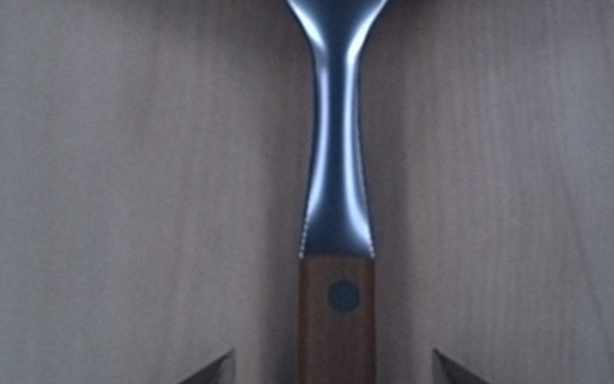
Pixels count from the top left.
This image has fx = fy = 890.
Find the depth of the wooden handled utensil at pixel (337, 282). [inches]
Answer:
That's 6.2 in.
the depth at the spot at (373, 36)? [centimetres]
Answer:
Close to 19.6 cm.
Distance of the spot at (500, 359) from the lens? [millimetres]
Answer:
The depth is 179 mm.
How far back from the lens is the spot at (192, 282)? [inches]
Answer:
Estimated at 7.3 in.
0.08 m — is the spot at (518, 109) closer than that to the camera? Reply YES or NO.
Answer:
NO
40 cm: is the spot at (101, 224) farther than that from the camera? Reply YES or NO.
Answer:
NO
